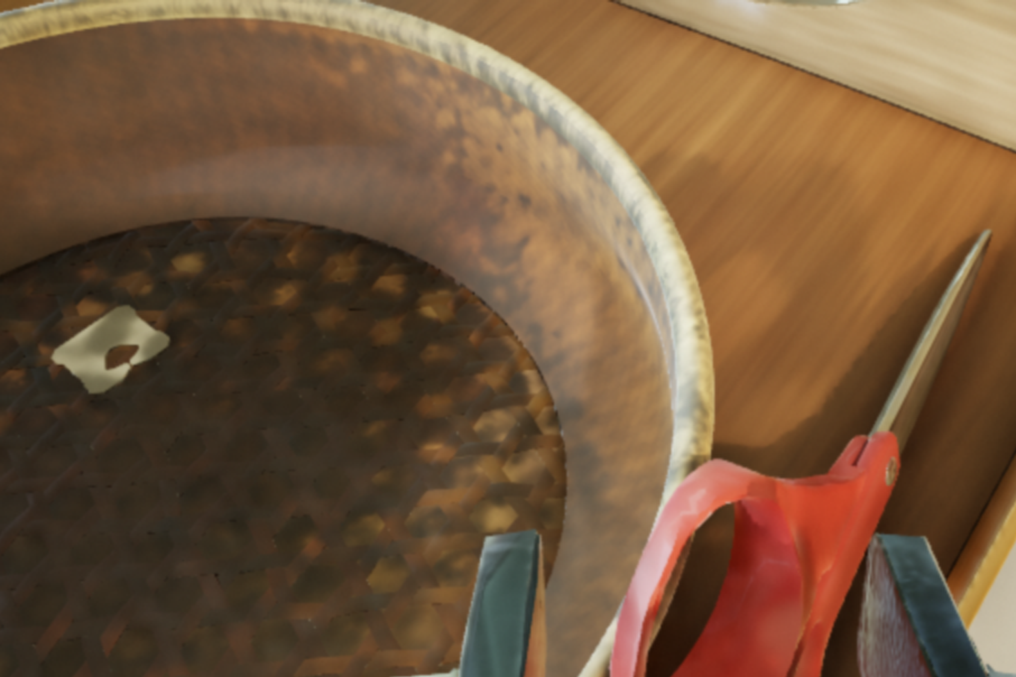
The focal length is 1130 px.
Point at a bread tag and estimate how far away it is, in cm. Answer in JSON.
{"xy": [105, 331], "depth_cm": 29.0}
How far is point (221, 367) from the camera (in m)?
0.284
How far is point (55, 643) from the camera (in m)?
0.240
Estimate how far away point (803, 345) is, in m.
0.292
